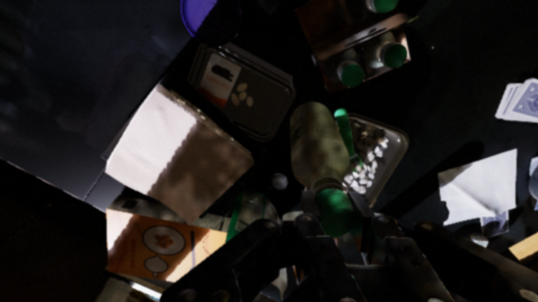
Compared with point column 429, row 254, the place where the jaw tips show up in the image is higher.
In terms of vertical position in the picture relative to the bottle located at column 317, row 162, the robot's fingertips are further down.
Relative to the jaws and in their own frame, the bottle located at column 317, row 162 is 0.5 centimetres to the left, 2.2 centimetres up and 2.4 centimetres forward.
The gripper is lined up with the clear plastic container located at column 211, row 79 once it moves 15.0 centimetres to the left and 8.7 centimetres up.
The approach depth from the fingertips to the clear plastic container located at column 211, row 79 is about 31.9 centimetres.
